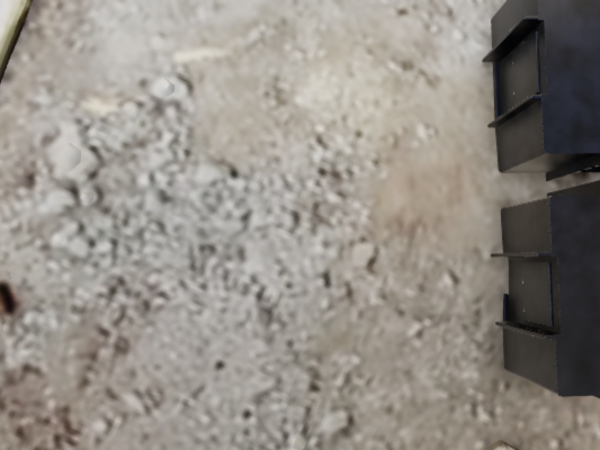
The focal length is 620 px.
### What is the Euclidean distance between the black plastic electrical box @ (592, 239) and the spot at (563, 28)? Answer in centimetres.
7.0

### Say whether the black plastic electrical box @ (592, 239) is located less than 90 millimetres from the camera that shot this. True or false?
false

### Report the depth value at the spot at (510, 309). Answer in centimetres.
23.5

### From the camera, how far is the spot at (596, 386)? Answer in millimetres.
192

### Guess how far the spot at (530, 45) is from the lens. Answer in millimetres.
208

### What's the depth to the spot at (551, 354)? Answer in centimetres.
19.6

